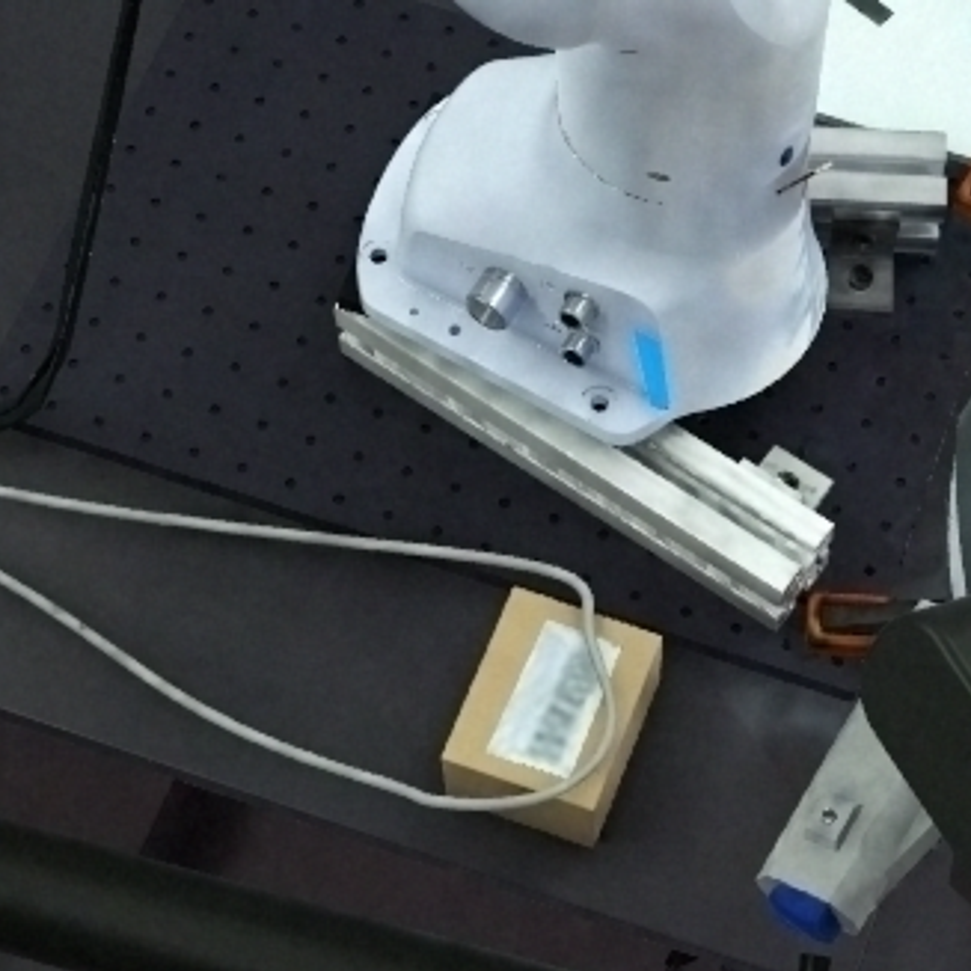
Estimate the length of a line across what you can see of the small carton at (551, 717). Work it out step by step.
Physical span ≈ 6.3 cm
Edge pixels: (472, 684), (599, 738)
Span in the image = √((599 − 472)² + (738 − 684)²) = 138 px
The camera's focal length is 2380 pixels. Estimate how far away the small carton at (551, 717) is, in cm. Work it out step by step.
Depth = focal length × physical span / span in the image = 2380 × 6.3 / 138 = 108.7 cm
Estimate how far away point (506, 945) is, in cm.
170.8
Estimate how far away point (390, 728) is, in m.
1.12
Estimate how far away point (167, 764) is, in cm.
111.6
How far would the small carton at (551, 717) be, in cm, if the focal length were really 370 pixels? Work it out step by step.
Depth = focal length × physical span / span in the image = 370 × 6.3 / 138 = 16.9 cm
